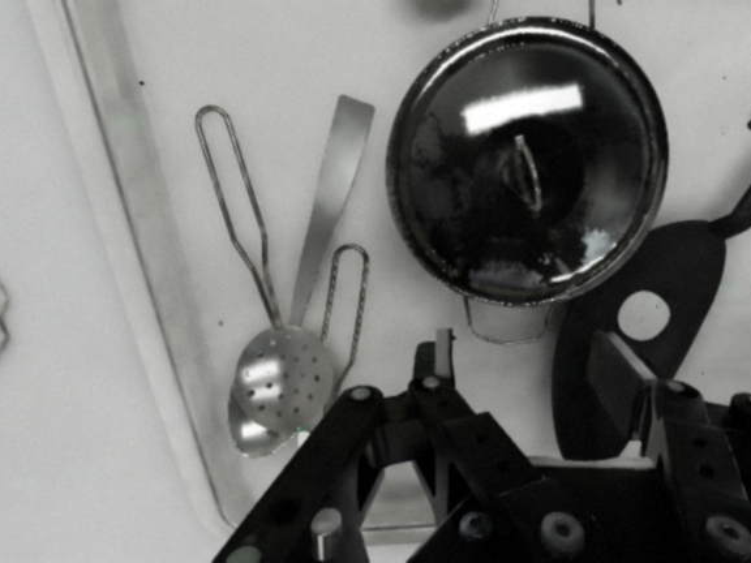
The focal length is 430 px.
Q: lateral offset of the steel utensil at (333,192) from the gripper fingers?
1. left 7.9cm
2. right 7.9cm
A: 1.
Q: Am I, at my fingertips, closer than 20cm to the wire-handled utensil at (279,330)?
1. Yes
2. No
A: 1.
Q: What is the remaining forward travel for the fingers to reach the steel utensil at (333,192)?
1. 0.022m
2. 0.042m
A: 2.
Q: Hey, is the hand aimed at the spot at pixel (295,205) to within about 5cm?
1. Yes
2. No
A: 2.
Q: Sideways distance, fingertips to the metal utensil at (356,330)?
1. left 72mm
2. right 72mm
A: 1.
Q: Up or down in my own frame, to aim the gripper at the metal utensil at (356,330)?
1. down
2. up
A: 1.
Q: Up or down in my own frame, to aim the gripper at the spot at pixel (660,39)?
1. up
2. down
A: 1.
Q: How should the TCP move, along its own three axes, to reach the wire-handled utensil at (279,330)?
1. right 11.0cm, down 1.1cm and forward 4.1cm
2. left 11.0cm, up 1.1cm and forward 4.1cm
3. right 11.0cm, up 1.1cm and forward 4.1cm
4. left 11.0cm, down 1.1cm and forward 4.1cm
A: 4.
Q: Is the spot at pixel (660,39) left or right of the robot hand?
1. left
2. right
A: 2.
